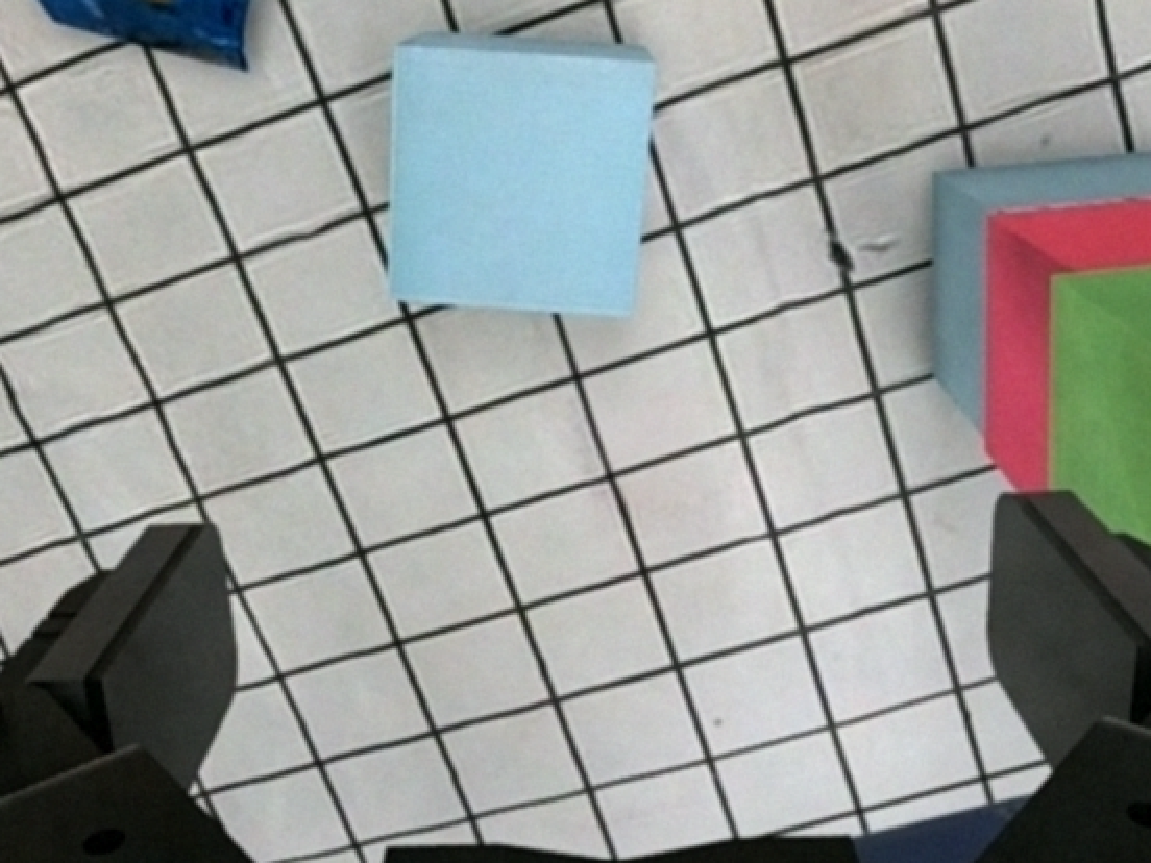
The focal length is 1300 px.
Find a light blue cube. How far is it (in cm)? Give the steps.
Position in the image: (551, 138)
Endpoints: (507, 308), (526, 37)
Apparent size = √((526 - 507)² + (308 - 37)²) = 272 px
True size ≈ 8.0 cm
Depth = focal length × true size / apparent size = 1300 × 8.0 / 272 = 38.2 cm
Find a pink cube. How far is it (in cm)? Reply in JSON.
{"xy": [1018, 447], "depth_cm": 34.3}
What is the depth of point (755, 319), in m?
0.438
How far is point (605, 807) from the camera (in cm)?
49.8
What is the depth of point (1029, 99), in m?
0.410
